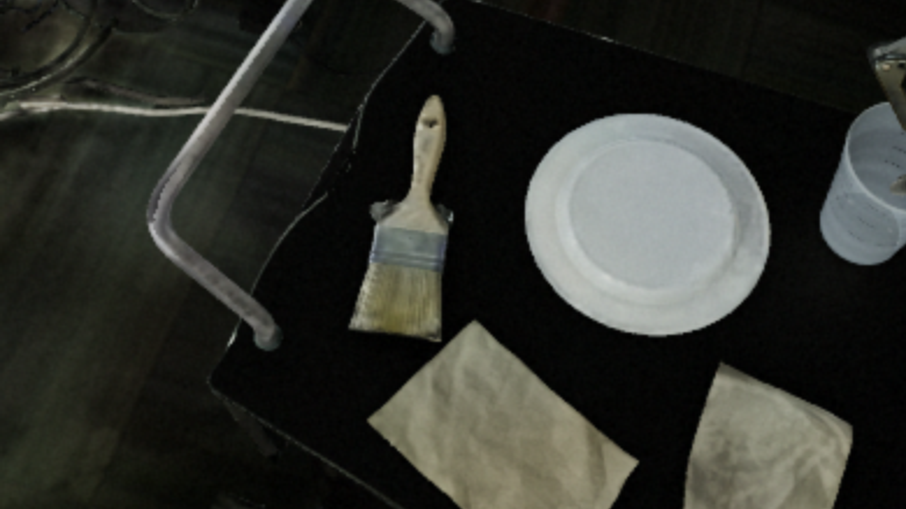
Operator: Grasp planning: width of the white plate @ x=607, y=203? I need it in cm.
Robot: 19 cm
